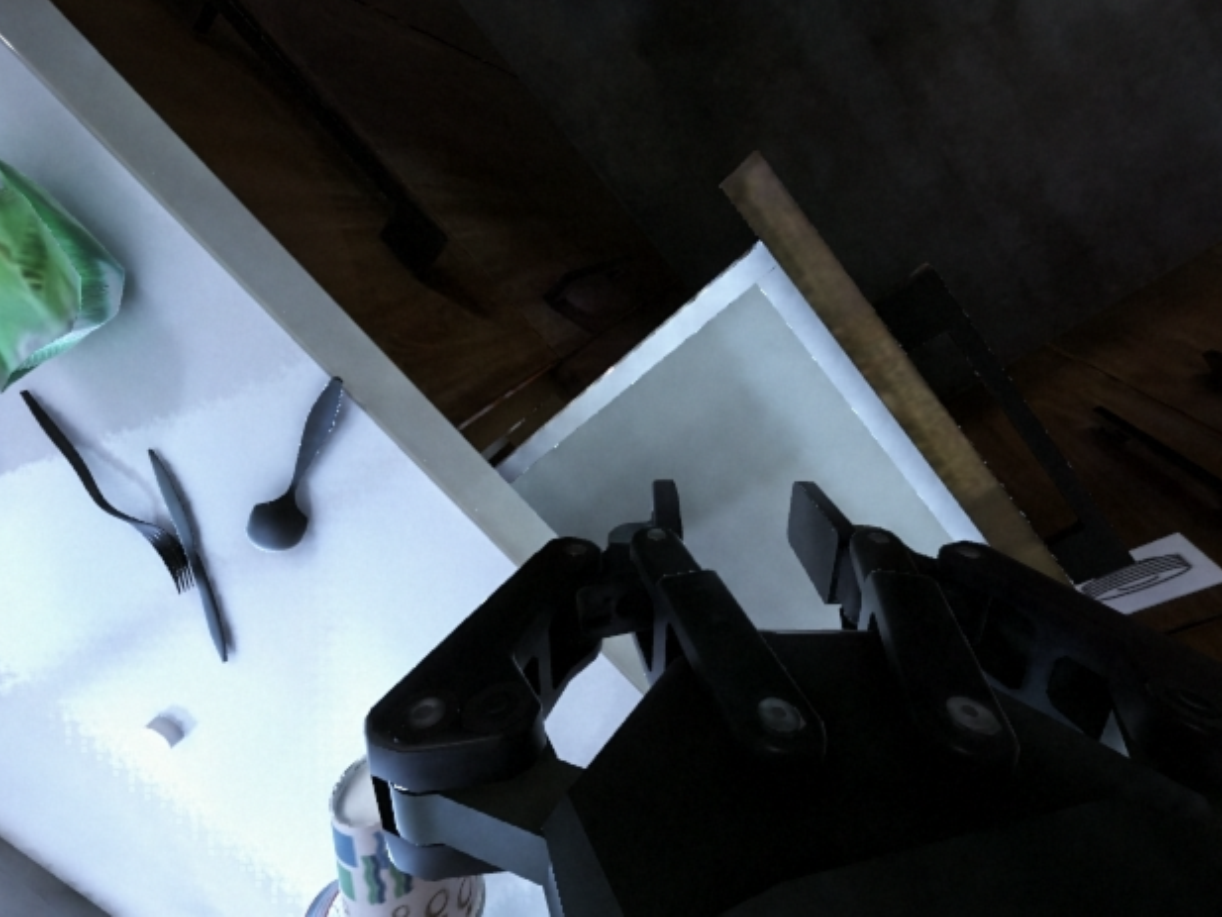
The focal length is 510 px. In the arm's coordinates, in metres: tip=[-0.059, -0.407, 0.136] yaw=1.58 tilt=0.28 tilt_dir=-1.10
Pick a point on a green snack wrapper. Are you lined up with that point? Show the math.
Green snack wrapper: pixel (22, 300)
Where the gripper would land: (756, 356)
Error right in the picture: about -0.323 m
Error up in the picture: about 0.042 m
Picture right, in the arm's axes = (cos(yaw), sin(yaw)) = (cos(1.58), sin(1.58)) = (-0.009, 1.000)
Picture up, in the arm's axes = (-sin(yaw), cos(yaw)) = (-1.000, -0.009)
Move = error right * picture right + error up * picture up = -0.323 * (-0.009, 1.000) + 0.042 * (-1.000, -0.009) = (-0.039, -0.323) m
Target = tip + move = (-0.059, -0.407) + (-0.039, -0.323) = (-0.098, -0.730) m
Distance to move = sqrt((-0.039)^2 + (-0.323)^2) = 0.325 m
Lined up (within 0.02 m)? 0.325 >= 0.02, so no
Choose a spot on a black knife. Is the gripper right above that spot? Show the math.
Black knife: pixel (171, 498)
Where the gripper would land: (756, 356)
Error right in the picture: about -0.323 m
Error up in the picture: about -0.075 m
Picture right, in the arm's axes = (cos(yaw), sin(yaw)) = (cos(1.58), sin(1.58)) = (-0.009, 1.000)
Picture up, in the arm's axes = (-sin(yaw), cos(yaw)) = (-1.000, -0.009)
Move = error right * picture right + error up * picture up = -0.323 * (-0.009, 1.000) + (-0.075) * (-1.000, -0.009) = (0.078, -0.322) m
Target = tip + move = (-0.059, -0.407) + (0.078, -0.322) = (0.019, -0.729) m
Distance to move = sqrt(0.078^2 + (-0.322)^2) = 0.331 m
Lined up (within 0.02 m)? 0.331 >= 0.02, so no
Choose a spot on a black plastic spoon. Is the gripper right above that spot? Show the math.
Black plastic spoon: pixel (284, 531)
Where the gripper would land: (756, 356)
Error right in the picture: about -0.235 m
Error up in the picture: about -0.077 m
Picture right, in the arm's axes = (cos(yaw), sin(yaw)) = (cos(1.58), sin(1.58)) = (-0.009, 1.000)
Picture up, in the arm's axes = (-sin(yaw), cos(yaw)) = (-1.000, -0.009)
Move = error right * picture right + error up * picture up = -0.235 * (-0.009, 1.000) + (-0.077) * (-1.000, -0.009) = (0.079, -0.234) m
Target = tip + move = (-0.059, -0.407) + (0.079, -0.234) = (0.020, -0.641) m
Distance to move = sqrt(0.079^2 + (-0.234)^2) = 0.247 m
Lined up (within 0.02 m)? 0.247 >= 0.02, so no
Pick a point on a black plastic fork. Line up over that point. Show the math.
Black plastic fork: pixel (171, 559)
Where the gripper would land: (756, 356)
Error right in the picture: about -0.344 m
Error up in the picture: about -0.124 m
Picture right, in the arm's axes = (cos(yaw), sin(yaw)) = (cos(1.58), sin(1.58)) = (-0.009, 1.000)
Picture up, in the arm's axes = (-sin(yaw), cos(yaw)) = (-1.000, -0.009)
Move = error right * picture right + error up * picture up = -0.344 * (-0.009, 1.000) + (-0.124) * (-1.000, -0.009) = (0.127, -0.343) m
Target = tip + move = (-0.059, -0.407) + (0.127, -0.343) = (0.068, -0.750) m
Distance to move = sqrt(0.127^2 + (-0.343)^2) = 0.366 m
Lined up already (within 0.02 m)? 0.366 >= 0.02, so no
